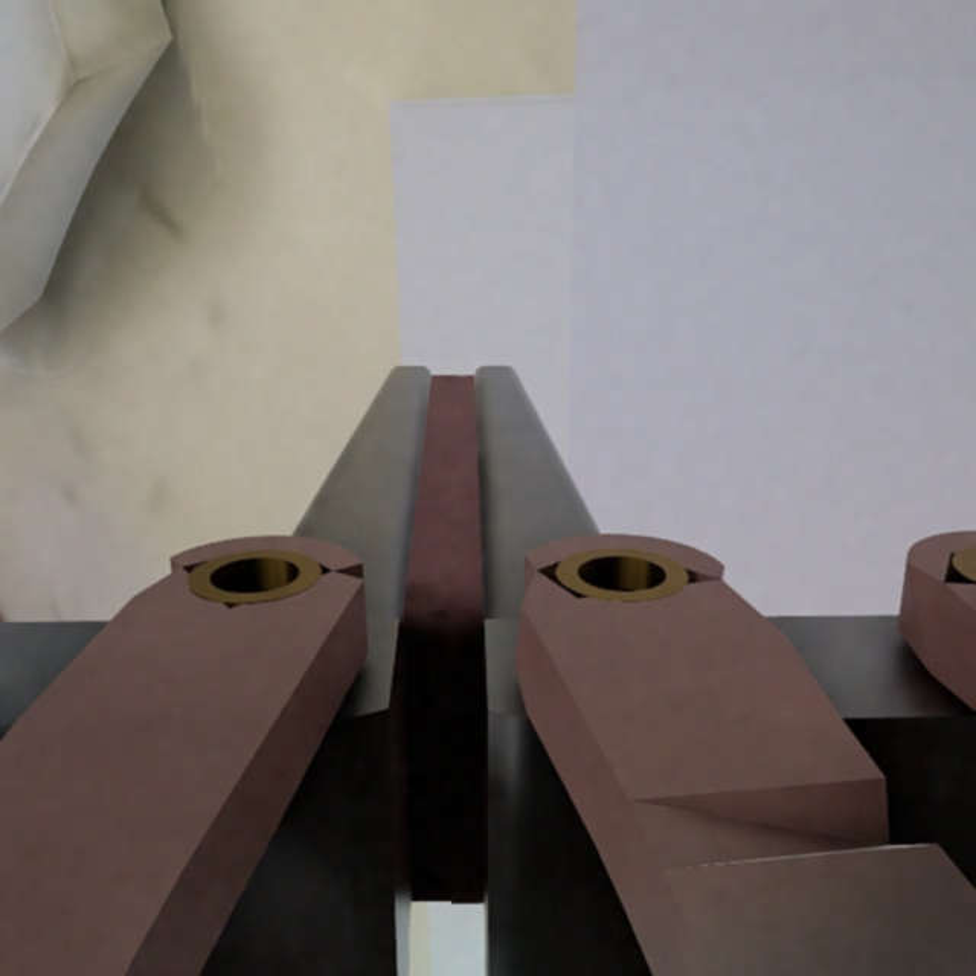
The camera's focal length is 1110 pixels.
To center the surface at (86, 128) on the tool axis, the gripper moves 2.4 inches left and 1.2 inches up.
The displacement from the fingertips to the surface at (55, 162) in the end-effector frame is 2.6 inches left, 1.0 inches up and 3.4 inches forward.
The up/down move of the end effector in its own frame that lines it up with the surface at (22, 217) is 0.6 inches up.
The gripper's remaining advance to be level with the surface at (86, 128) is 3.4 inches.
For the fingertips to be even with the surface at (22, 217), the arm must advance 3.7 inches.
